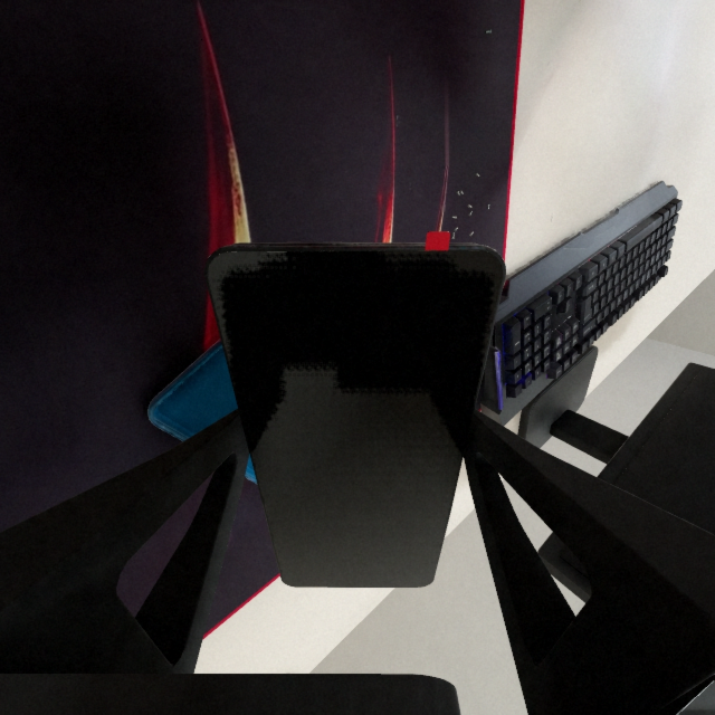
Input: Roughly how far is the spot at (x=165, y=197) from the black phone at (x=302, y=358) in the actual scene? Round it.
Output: about 11 cm
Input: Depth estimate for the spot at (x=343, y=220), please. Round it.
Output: about 20 cm
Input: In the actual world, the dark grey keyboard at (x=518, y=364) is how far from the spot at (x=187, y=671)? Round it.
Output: about 35 cm
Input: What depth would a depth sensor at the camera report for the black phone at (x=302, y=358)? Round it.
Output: about 9 cm
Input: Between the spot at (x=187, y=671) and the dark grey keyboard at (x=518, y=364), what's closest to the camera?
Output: the spot at (x=187, y=671)
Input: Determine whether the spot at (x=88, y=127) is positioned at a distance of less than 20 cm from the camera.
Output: yes
